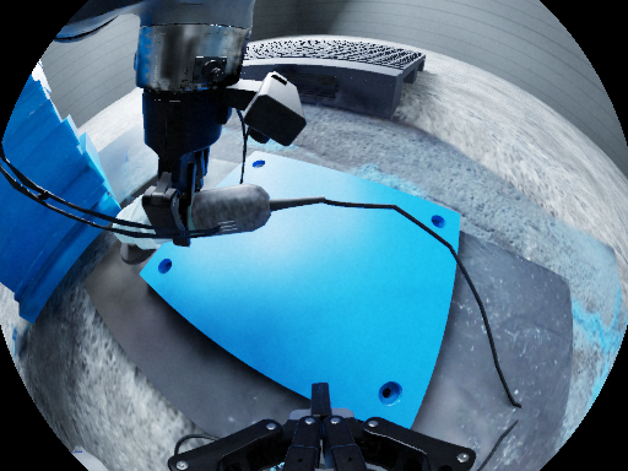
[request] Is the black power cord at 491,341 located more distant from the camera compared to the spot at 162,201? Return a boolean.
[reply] True
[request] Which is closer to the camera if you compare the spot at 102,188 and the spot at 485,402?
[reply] The spot at 485,402
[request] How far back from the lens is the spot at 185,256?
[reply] 32.2 cm
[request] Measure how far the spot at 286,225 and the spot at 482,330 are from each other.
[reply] 35.4 cm
